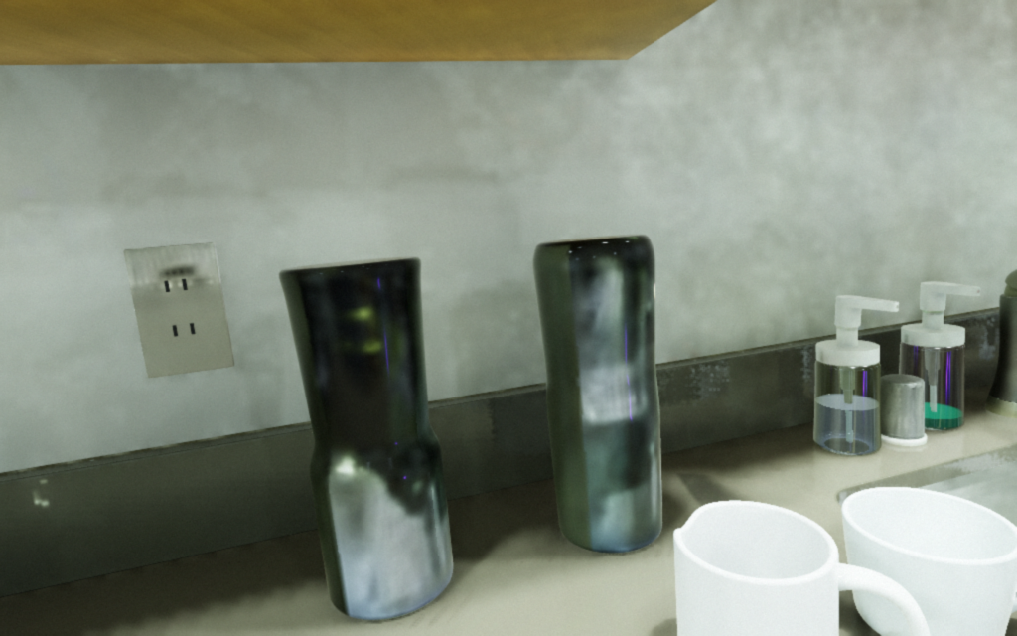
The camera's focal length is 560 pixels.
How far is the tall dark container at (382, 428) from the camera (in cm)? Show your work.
Actual span ~ 25.3 cm
Opposite edges: (349, 261), (388, 618)
Span in pixels = sqrt((388 - 349)**2 + (618 - 261)**2) = 359 px
Distance from the camera = focal length * actual span / span in pixels = 560 * 25.3 / 359 = 39.5 cm
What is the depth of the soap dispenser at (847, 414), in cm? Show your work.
Actual span ~ 9.6 cm
Opposite edges: (846, 455), (849, 365)
Span in pixels = sqrt((849 - 846)**2 + (455 - 365)**2) = 90 px
Distance from the camera = focal length * actual span / span in pixels = 560 * 9.6 / 90 = 59.7 cm
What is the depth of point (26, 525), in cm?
46.9
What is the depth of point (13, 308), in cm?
46.9
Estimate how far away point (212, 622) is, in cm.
41.5
